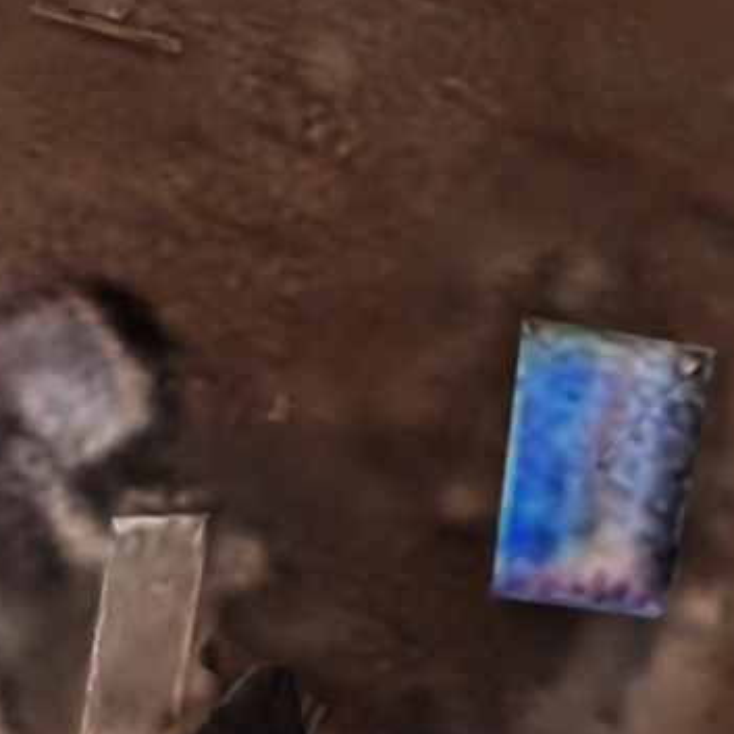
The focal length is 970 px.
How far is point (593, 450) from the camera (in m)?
0.124
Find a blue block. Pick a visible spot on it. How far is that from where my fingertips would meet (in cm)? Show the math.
Where the fingertips would meet: at (540, 705), depth ≈ 9.9 cm
Blue block: at (583, 387), depth ≈ 12.7 cm
Ahead = object depth - fingertip depth = 12.7 - 9.9 = 2.8 cm
Right of the fingertips ≈ 0.7 cm
Down from the fingertips ≈ -3.3 cm
Straight-line distance = √(ahead² + right² + down²) = √(2.8² + 0.7² + (-3.3)²) = 4.4 cm
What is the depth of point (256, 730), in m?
0.085
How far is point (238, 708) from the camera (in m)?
0.088
